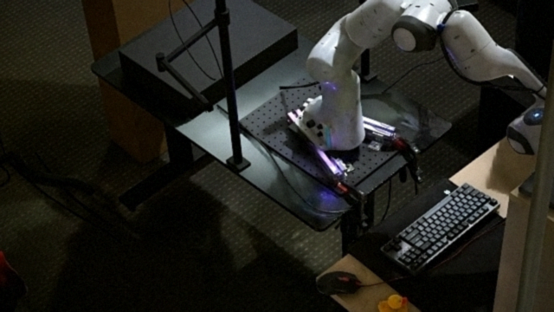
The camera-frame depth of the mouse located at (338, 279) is 3.08 m.
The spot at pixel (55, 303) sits 4.10 m from the camera.
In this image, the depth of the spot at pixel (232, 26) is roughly 3.84 m.
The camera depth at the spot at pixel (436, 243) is 3.15 m.
